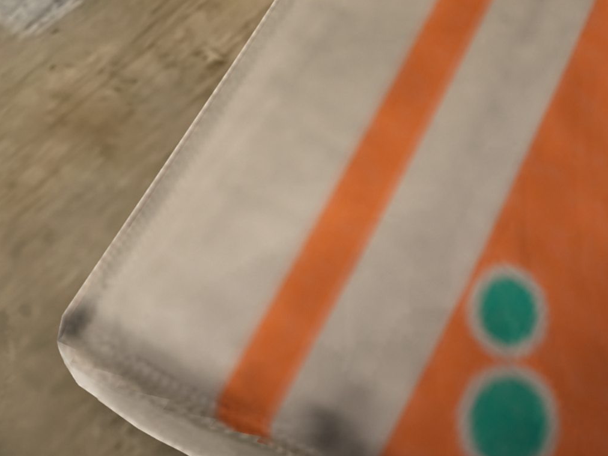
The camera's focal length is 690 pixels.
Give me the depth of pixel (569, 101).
Around 89 millimeters.
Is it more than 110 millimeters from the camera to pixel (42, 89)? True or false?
True.
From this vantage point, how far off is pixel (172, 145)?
Around 212 millimeters.
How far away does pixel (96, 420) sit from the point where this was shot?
Around 178 millimeters.
